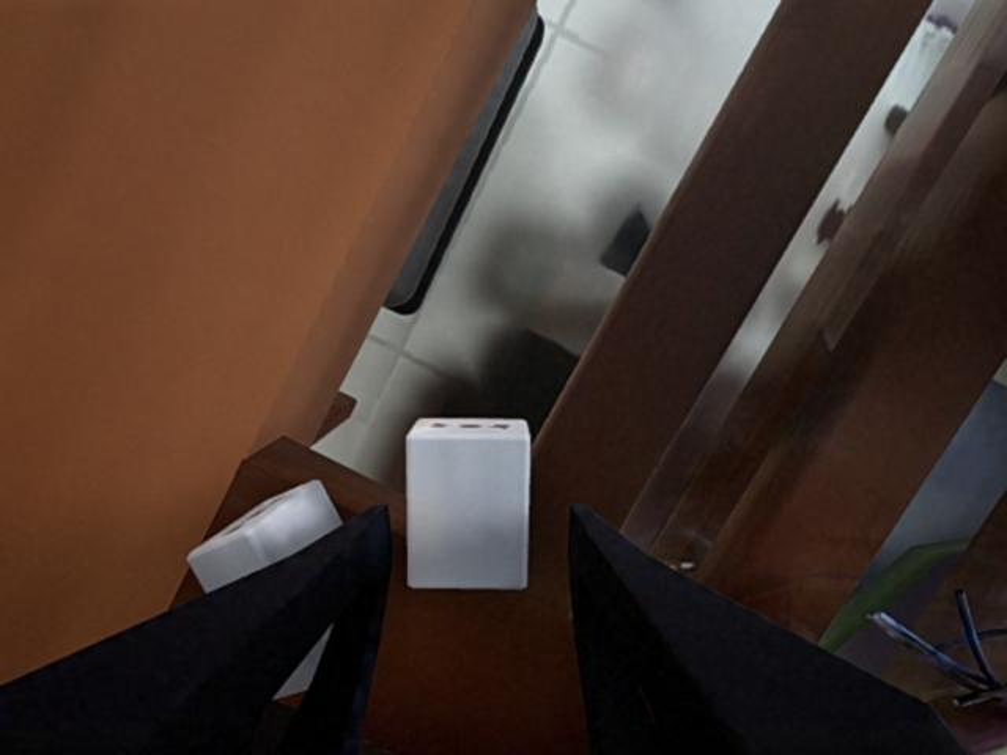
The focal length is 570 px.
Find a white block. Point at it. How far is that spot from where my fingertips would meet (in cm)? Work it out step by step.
Where the fingertips would meet: pixel (479, 530), depth ≈ 12.1 cm
White block: pixel (455, 496), depth ≈ 11.5 cm
Ahead = object depth − fingertip depth = 11.5 − 12.1 = -0.6 cm
Right of the fingertips ≈ -0.5 cm
Down from the fingertips ≈ -0.8 cm
Straight-line distance = √(ahead² + right² + down²) = √((-0.6)² + (-0.5)² + (-0.8)²) = 1.1 cm
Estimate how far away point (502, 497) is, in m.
0.115
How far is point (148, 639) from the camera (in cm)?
5.9
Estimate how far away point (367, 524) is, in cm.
10.2
